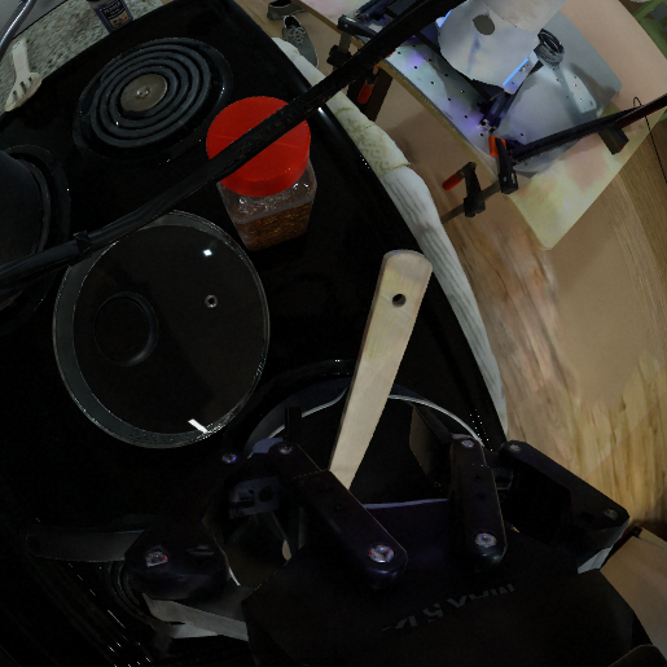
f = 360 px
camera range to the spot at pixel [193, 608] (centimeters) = 6
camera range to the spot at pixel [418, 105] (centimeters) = 126
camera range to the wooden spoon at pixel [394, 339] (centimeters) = 19
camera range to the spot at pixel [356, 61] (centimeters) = 8
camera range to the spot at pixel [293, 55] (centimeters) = 37
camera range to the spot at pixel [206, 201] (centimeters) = 31
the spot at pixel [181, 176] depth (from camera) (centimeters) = 30
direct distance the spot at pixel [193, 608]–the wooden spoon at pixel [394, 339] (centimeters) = 16
